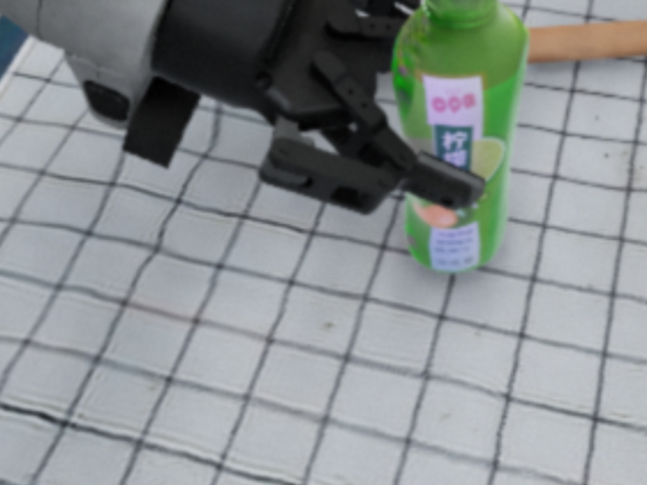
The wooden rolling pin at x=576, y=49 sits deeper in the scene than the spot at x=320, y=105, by 17.2 cm.
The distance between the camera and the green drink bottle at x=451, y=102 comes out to 35.1 cm.
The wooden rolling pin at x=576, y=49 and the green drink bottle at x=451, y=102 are 24.3 cm apart.
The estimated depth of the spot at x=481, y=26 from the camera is 33.5 cm.
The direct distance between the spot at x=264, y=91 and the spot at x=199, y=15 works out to 4.4 cm.
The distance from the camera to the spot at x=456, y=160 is 38.4 cm.
